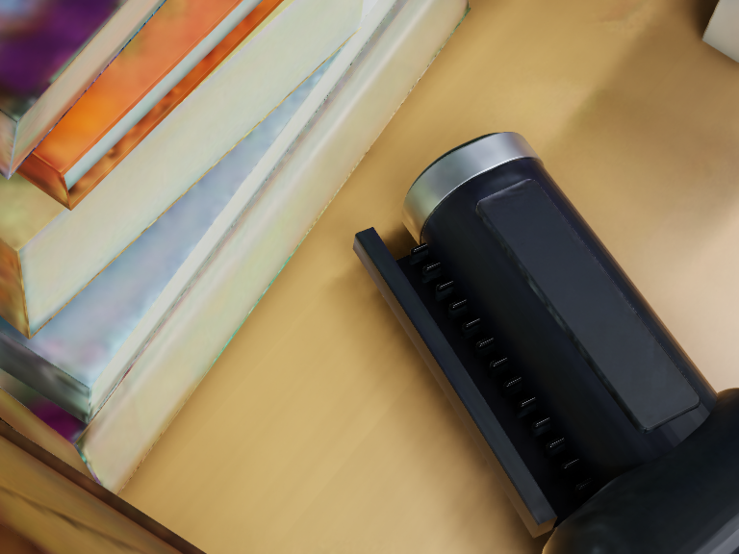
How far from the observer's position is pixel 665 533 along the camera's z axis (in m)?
0.452

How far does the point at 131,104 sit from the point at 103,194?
57 millimetres

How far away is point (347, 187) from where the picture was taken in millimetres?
562

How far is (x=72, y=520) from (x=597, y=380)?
14.9 centimetres

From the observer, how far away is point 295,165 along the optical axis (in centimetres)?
53.0

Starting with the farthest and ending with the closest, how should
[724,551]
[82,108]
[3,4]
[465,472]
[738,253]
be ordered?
1. [738,253]
2. [465,472]
3. [724,551]
4. [82,108]
5. [3,4]

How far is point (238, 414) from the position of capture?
1.709 ft

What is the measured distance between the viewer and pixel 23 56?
0.364 meters

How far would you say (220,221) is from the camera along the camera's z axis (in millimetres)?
494

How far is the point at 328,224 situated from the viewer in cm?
55.5

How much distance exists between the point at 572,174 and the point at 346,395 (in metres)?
0.111

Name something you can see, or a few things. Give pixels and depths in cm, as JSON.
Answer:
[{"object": "orange book", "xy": [213, 31], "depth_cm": 41.9}]

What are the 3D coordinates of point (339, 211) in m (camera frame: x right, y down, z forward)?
(-0.010, -0.021, 0.558)

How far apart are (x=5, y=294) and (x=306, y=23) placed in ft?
0.374

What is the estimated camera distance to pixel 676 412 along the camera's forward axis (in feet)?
1.581

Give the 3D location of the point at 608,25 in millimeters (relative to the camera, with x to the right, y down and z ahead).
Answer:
(83, -87, 604)

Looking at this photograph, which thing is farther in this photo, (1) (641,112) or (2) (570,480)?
(1) (641,112)

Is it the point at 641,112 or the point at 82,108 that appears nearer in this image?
the point at 82,108
